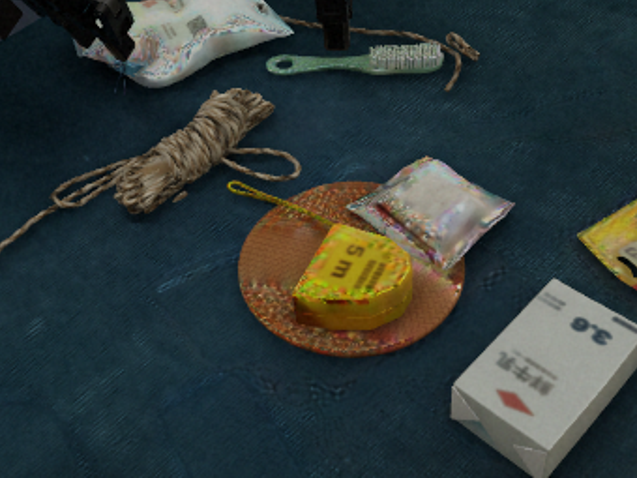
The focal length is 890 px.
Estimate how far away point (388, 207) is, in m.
0.648
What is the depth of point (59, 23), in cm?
79.2
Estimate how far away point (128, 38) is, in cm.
78.3
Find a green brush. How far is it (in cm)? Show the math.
Pixel: (401, 59)
Edges: (266, 65), (443, 57)
Size in pixels = sqrt((443 - 266)^2 + (65 - 57)^2) = 177 px
True size ≈ 16.1 cm
Distance = focal length * true size / size in pixels = 890 * 16.1 / 177 = 81.0 cm
